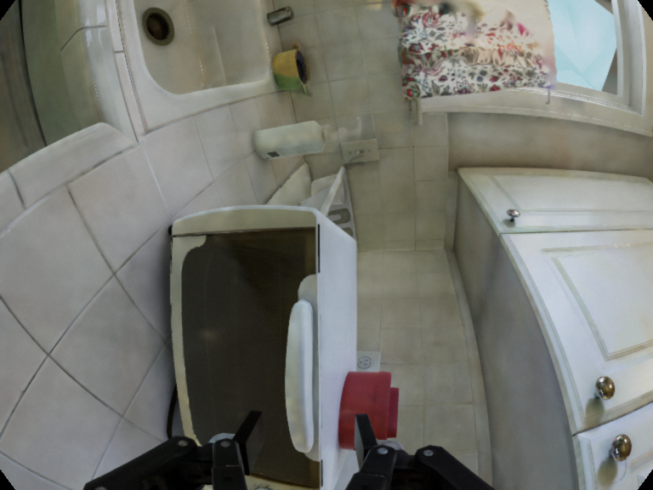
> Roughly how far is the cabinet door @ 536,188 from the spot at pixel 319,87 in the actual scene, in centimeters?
66.6 centimeters
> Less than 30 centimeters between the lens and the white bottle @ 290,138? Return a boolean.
false
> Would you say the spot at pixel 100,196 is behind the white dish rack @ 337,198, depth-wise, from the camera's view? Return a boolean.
false
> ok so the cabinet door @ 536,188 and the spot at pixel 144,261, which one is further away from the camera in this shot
the cabinet door @ 536,188
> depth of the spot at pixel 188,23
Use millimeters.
493 millimeters
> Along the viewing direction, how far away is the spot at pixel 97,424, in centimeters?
16.0 centimeters
